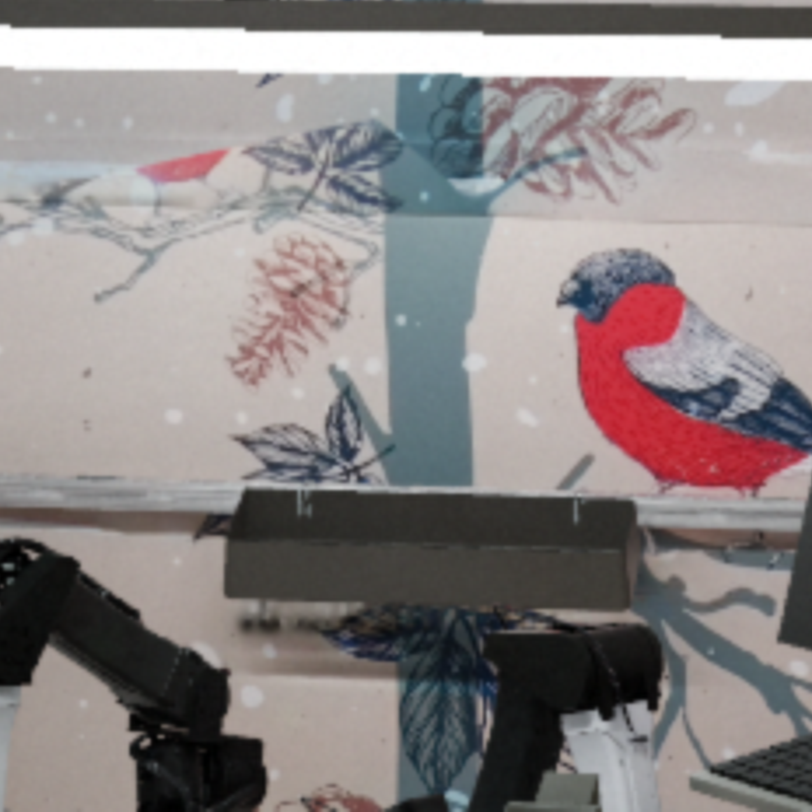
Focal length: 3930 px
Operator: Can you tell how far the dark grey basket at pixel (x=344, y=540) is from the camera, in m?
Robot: The distance from the camera to the dark grey basket at pixel (x=344, y=540) is 3.96 m.
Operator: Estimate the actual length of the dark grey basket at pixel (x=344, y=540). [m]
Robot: A ruler laid along the dark grey basket at pixel (x=344, y=540) would read about 0.41 m.
